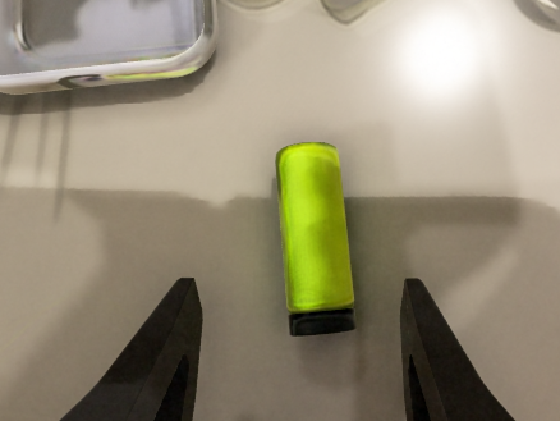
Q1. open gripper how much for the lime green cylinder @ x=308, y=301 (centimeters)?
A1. 1.7 cm

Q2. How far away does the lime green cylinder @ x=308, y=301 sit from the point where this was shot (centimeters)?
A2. 14.2 cm

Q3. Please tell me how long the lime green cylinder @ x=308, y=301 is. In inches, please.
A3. 1.9 in

